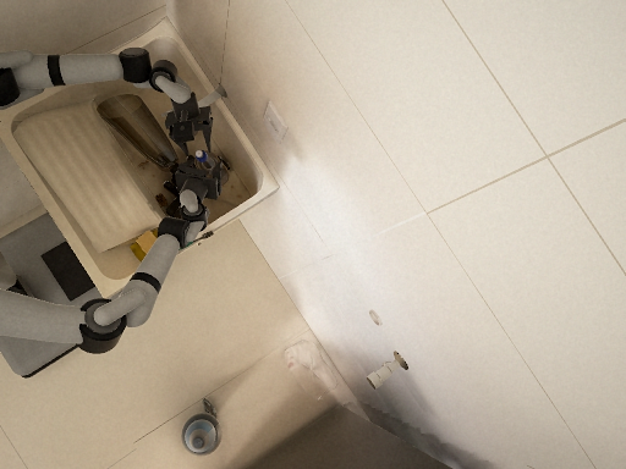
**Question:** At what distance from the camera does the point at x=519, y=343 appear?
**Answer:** 84 centimetres

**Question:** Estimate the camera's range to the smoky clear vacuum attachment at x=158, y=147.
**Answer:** 166 centimetres

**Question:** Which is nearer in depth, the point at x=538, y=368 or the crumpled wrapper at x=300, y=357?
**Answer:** The point at x=538, y=368

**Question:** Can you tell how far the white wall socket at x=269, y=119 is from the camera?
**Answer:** 124 centimetres

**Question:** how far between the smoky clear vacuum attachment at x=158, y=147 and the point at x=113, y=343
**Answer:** 79 centimetres

